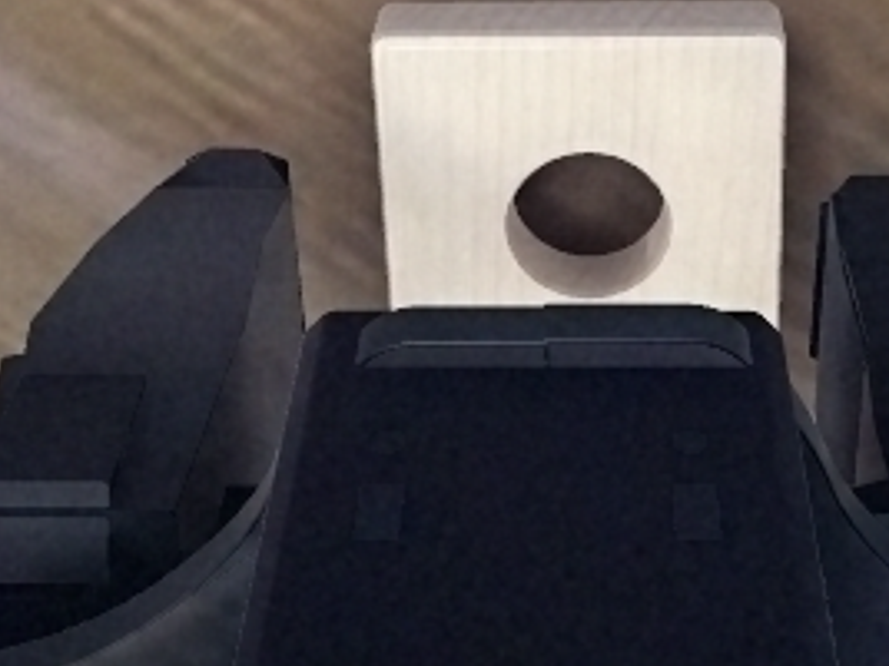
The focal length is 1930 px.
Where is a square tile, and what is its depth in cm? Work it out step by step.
Pixel: (728, 57)
Opposite edges: (378, 165), (782, 165)
Size in pixels = 782 − 378 = 404 px
True size ≈ 4.3 cm
Distance from the camera = focal length × true size / size in pixels = 1930 × 4.3 / 404 = 20.5 cm
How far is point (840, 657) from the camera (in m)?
0.116
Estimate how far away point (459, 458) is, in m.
0.098
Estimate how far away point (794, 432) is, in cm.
10.2
